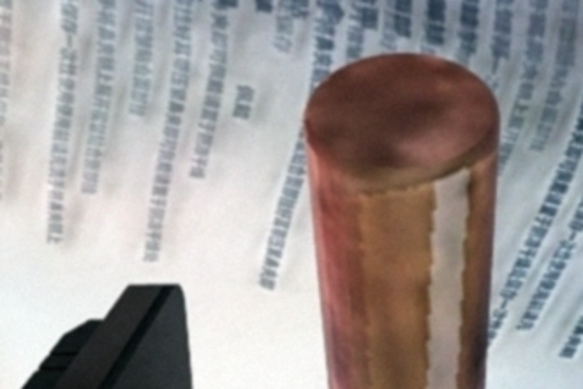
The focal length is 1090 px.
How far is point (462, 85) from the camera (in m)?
0.133
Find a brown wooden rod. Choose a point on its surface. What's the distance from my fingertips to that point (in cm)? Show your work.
Where the fingertips would meet: at (425, 342), depth: about 15.5 cm
Brown wooden rod: at (430, 259), depth: about 13.3 cm
Forward = object depth - fingertip depth = 13.3 - 15.5 = -2.2 cm
Right of the fingertips: about 0.0 cm
Down from the fingertips: about -1.3 cm
Straight-line distance = sqrt(forward^2 + right^2 + down^2) = sqrt((-2.2)^2 + 0.0^2 + (-1.3)^2) = 2.6 cm
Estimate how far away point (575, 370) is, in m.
0.280
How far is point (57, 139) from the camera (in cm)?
23.4
